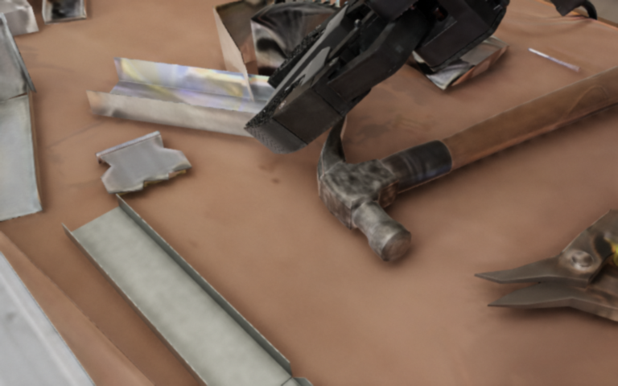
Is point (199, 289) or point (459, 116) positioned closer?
point (199, 289)

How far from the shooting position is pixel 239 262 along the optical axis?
0.386 m

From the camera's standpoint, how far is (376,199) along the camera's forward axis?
392 millimetres

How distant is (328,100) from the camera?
0.374 m

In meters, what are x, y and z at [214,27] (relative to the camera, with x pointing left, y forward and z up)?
(0.078, 0.574, 0.137)

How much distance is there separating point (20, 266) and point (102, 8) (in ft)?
1.021

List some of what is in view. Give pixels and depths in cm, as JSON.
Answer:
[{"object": "yellow handled tin snips", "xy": [591, 260], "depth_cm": 35.3}, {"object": "small metal scrap", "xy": [149, 156], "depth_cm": 44.4}]

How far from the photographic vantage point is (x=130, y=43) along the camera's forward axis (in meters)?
0.558

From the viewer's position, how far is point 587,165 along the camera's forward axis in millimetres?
440

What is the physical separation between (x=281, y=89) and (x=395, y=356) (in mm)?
190

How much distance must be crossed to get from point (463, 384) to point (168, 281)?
6.40 inches

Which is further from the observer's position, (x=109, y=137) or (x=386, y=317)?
(x=109, y=137)

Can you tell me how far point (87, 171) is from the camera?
0.445 metres

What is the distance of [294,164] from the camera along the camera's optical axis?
1.464ft

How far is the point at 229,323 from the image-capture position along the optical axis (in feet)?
1.164

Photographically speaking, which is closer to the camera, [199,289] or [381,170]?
[199,289]

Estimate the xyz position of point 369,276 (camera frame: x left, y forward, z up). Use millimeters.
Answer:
(-33, 378, -45)

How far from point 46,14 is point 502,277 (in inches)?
17.59
